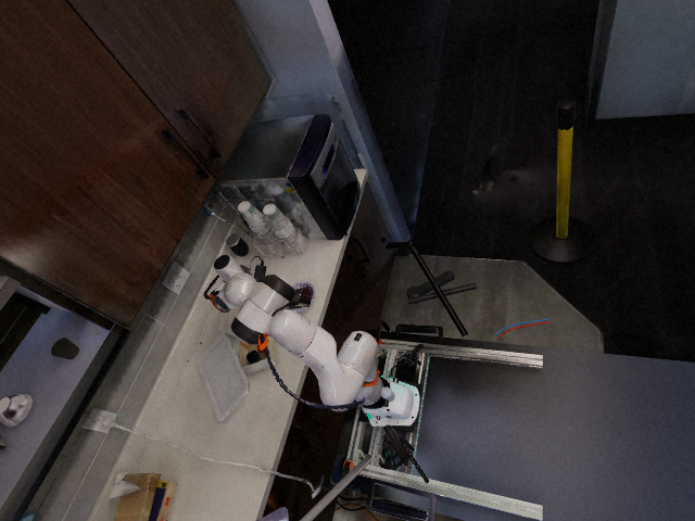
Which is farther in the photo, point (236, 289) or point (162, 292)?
point (162, 292)

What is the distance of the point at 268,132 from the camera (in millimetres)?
1851

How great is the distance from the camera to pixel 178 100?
134.0 centimetres

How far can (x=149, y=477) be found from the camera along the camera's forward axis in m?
1.51

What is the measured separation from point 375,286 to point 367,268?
6.69 inches

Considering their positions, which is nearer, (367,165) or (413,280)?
(367,165)

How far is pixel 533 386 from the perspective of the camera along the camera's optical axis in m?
1.41

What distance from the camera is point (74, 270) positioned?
106.8 cm

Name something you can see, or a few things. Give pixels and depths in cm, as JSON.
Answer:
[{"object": "white power cable", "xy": [111, 424], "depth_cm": 151.2}, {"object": "wooden cabinet door", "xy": [207, 87], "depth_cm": 145.3}, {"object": "stanchion", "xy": [572, 239], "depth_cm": 241.5}, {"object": "white tote lid", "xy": [230, 392], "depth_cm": 164.6}]

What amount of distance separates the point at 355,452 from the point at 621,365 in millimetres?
955

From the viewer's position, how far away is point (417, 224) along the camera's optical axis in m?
2.93

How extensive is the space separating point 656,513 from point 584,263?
1.51 meters

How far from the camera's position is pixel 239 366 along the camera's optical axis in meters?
1.66

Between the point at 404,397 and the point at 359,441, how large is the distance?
0.24 meters

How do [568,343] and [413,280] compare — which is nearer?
[568,343]

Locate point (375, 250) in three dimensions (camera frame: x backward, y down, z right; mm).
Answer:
(-2363, -60, 162)

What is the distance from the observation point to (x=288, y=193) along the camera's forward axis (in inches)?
67.93

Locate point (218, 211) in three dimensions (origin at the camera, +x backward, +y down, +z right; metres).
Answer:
(-2.021, -0.247, -0.643)
